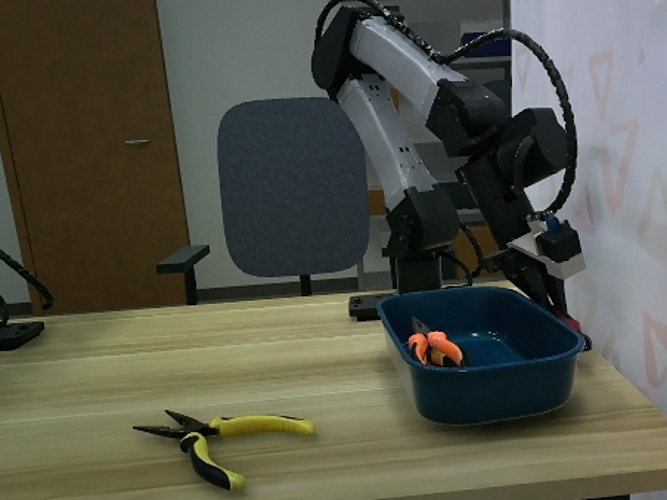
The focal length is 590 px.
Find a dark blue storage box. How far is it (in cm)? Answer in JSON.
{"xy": [502, 345], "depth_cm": 67.2}
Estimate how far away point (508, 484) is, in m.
0.417
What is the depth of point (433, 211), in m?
0.770
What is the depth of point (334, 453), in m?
0.471
